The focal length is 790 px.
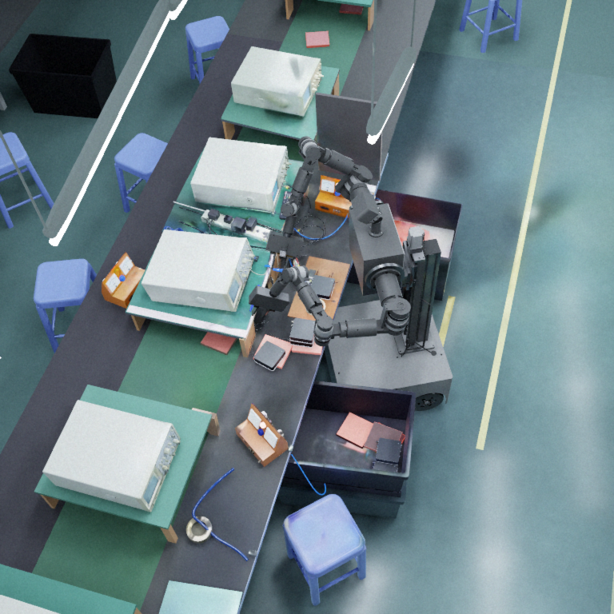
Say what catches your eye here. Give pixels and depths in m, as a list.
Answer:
- oscilloscope (207, 275): 3.479 m
- blue plastic stool (334, 530): 3.382 m

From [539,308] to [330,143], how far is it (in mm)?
1546

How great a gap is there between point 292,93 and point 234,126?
49.7cm

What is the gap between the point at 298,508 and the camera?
12.855ft

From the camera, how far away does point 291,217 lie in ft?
11.61

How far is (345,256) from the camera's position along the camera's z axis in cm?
393.6

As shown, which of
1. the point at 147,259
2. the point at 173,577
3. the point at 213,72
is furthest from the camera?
the point at 213,72

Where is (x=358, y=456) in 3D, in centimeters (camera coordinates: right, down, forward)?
(24.1, 69.5, 368.7)

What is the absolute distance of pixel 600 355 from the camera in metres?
4.34

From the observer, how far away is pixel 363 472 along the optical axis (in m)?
3.39

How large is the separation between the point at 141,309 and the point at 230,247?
1.625 feet

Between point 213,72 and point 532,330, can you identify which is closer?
point 532,330

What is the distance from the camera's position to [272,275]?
3778 mm

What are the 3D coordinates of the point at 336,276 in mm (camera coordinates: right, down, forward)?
(142, -150, 3858)

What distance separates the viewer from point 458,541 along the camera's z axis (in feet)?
12.44

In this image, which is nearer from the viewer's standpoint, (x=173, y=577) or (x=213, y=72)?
(x=173, y=577)

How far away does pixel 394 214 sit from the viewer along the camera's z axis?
4699 mm

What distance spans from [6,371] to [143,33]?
2828 millimetres
